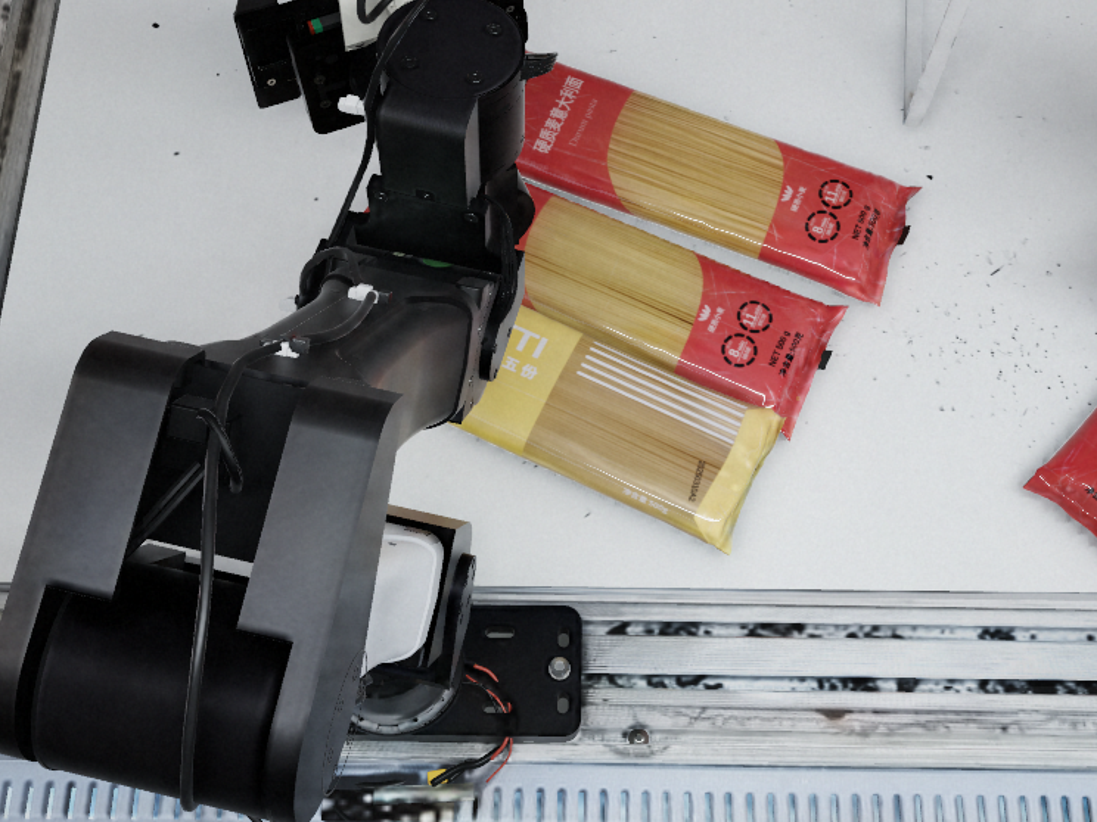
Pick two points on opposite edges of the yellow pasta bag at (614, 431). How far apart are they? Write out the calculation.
Real size ≈ 8.3 cm
Edges: (588, 488), (648, 361)
Size in the image = sqrt((648 - 588)^2 + (488 - 361)^2) = 140 px
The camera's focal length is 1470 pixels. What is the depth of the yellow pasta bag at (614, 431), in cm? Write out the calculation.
Distance = focal length * real size / size in the image = 1470 * 8.3 / 140 = 87.2 cm
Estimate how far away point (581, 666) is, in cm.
77.8
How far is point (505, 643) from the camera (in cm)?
78.3
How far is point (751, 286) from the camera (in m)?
0.872
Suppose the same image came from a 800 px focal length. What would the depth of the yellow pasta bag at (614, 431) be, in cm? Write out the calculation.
Distance = focal length * real size / size in the image = 800 * 8.3 / 140 = 47.4 cm
